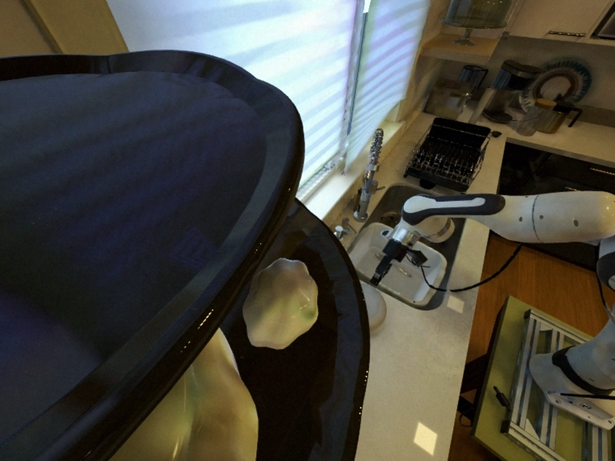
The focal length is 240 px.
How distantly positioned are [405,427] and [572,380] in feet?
1.749

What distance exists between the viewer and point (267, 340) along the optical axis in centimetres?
13.0

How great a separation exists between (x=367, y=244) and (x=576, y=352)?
0.758m

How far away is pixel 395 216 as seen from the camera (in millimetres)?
1471

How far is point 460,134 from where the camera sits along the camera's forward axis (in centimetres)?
139.0

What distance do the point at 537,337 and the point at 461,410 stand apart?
0.650 metres

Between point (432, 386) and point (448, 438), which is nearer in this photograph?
point (448, 438)

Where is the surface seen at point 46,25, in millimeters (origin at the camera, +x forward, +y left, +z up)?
(199, 218, 172)

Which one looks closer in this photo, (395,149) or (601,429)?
(601,429)

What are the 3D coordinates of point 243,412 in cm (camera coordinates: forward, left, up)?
(8.9, 2.4, -6.9)

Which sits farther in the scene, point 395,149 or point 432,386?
point 395,149

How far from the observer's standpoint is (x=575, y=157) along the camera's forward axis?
1.550 metres

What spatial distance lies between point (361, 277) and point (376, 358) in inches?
13.77

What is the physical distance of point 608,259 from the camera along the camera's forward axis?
1.423 ft

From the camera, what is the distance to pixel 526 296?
1.851 m

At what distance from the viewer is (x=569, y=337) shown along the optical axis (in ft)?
2.963

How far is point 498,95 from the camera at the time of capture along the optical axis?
1.781 metres
